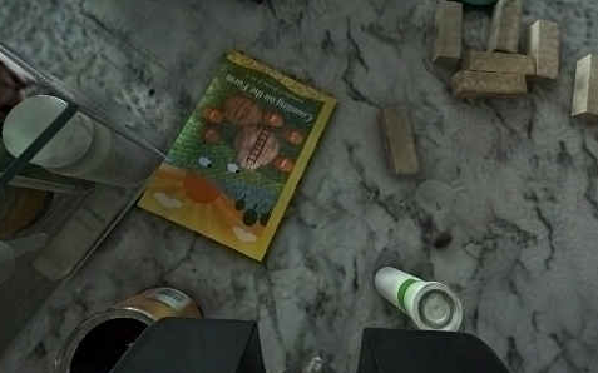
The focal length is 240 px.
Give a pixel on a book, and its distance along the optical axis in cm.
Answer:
(253, 109), 25.9 cm

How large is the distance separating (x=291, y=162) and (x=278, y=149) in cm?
1.9

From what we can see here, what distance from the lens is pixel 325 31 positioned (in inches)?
11.31

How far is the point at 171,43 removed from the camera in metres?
0.278

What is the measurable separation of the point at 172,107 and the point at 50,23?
0.601ft

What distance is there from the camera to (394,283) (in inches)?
8.12

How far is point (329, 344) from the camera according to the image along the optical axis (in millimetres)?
242

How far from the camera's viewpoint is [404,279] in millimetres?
199

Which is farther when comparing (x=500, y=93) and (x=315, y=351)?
(x=500, y=93)

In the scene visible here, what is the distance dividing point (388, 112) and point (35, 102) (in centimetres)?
29.2

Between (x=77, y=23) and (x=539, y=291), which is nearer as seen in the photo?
(x=539, y=291)

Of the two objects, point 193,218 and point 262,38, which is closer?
point 193,218

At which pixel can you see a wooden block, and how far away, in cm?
(400, 130), 25.8 cm

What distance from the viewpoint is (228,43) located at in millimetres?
281

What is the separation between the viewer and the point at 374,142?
271 millimetres

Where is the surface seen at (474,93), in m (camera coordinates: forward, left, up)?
(0.270, -0.196, 0.106)

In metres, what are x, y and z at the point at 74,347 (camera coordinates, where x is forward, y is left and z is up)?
(0.178, 0.162, -0.115)

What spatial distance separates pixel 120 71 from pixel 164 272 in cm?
23.0

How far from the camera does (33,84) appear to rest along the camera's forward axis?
0.595ft

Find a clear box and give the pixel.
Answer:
(1, 294)
